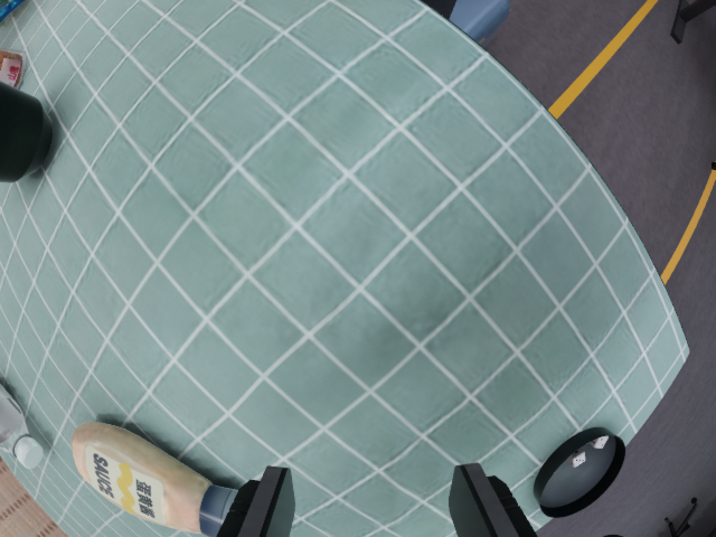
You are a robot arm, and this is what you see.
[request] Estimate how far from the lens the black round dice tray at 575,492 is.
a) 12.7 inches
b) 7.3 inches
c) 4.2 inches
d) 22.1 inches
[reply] b) 7.3 inches
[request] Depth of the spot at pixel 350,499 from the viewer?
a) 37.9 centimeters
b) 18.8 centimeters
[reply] b) 18.8 centimeters
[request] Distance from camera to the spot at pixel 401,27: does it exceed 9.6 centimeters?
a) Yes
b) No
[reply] a) Yes
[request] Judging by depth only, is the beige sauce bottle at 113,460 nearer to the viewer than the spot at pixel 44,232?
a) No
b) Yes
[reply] b) Yes
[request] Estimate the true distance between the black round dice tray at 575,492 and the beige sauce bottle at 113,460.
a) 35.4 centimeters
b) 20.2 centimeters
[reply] a) 35.4 centimeters
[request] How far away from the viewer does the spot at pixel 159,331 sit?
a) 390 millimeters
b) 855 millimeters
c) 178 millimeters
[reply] c) 178 millimeters
